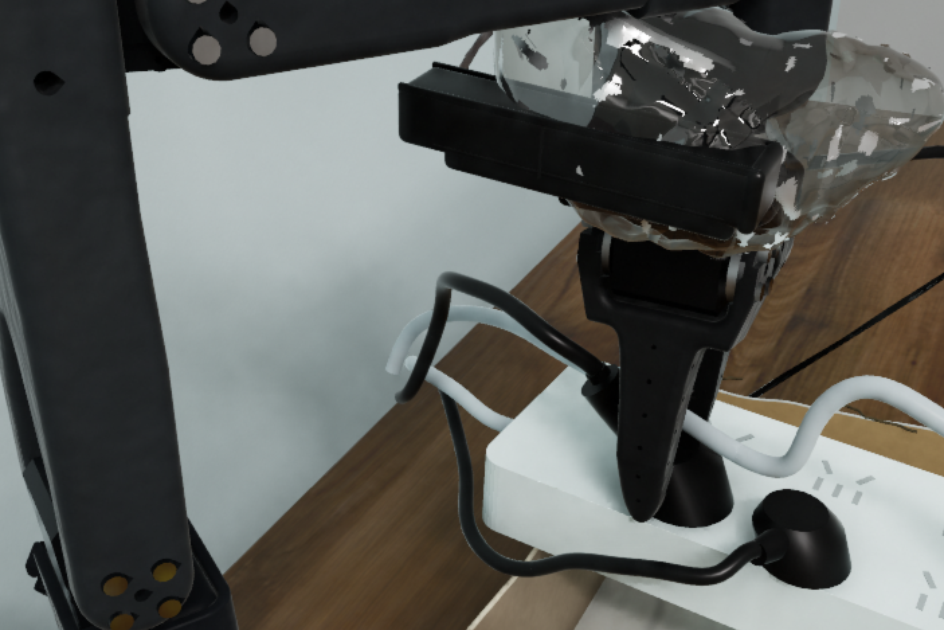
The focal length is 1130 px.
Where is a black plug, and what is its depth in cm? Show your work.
Pixel: (802, 552)
Edge pixels: (800, 588), (803, 491)
Apparent size = sqrt((803 - 800)^2 + (588 - 491)^2) = 97 px
Actual size: about 2.9 cm
Distance = focal length * actual size / apparent size = 1130 * 2.9 / 97 = 33.8 cm
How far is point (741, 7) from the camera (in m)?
0.258
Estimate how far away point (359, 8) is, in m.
0.199
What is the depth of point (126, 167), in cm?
19.6
